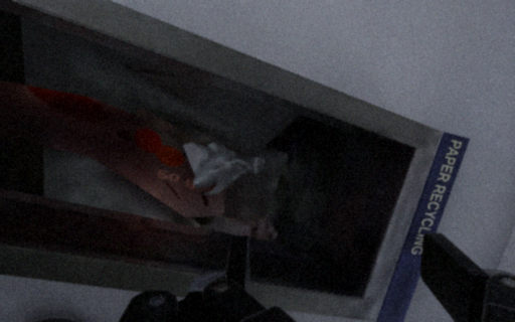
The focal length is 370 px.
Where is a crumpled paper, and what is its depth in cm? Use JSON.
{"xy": [205, 159], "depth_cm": 37.4}
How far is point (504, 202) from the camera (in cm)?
33.2
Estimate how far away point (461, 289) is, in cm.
12.8
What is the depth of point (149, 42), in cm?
21.3
